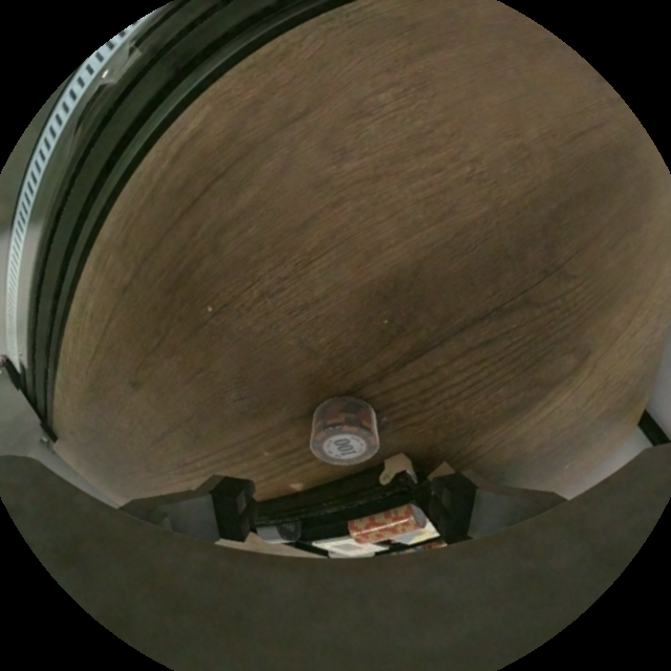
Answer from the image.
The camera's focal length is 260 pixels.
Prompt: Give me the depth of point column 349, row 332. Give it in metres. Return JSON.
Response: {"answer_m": 0.133}

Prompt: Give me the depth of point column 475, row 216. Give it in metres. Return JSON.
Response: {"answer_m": 0.101}

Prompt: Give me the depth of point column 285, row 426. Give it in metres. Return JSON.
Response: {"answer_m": 0.170}

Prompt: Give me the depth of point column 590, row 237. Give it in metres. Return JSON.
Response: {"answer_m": 0.097}

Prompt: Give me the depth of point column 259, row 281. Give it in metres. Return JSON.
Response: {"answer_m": 0.120}

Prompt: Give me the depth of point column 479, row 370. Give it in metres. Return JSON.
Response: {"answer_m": 0.145}

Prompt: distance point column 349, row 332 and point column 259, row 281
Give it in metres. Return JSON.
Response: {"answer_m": 0.053}

